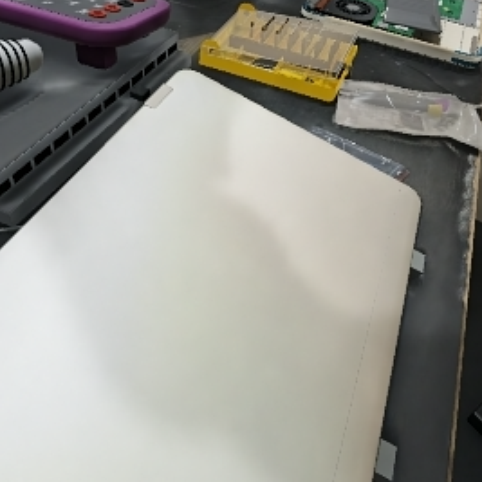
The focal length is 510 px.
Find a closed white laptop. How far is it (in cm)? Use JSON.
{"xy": [103, 426], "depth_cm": 23.6}
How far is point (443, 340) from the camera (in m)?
0.347
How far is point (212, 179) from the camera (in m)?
0.359
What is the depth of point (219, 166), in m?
0.369
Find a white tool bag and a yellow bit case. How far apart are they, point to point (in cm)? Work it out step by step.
White tool bag: pixel (381, 96), depth ≈ 53.4 cm
Yellow bit case: pixel (298, 40), depth ≈ 56.8 cm
Gap in the image plane ≈ 10.9 cm
Depth gap = 56.8 - 53.4 = 3.4 cm
Distance = sqrt(gap in the image plane^2 + depth gap^2) = sqrt(10.9^2 + 3.4^2) = 11.4 cm
